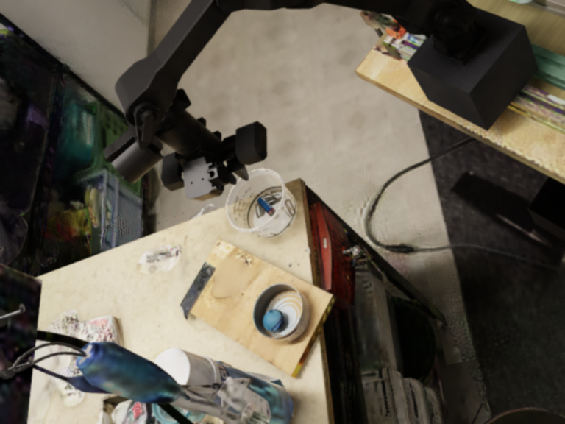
<question>How far off is the round open container at [293, 332] from whoever took this picture?
A: 0.63 metres
B: 0.28 metres
C: 0.42 metres
D: 0.94 metres</question>
<answer>D</answer>
<question>Depth of the spot at pixel [403, 236] from the viewer?
A: 1.99 metres
B: 1.32 metres</question>
<answer>A</answer>
<question>Is the spot at pixel [355, 135] less than 5 metres from the camera?
A: Yes
B: No</question>
<answer>A</answer>
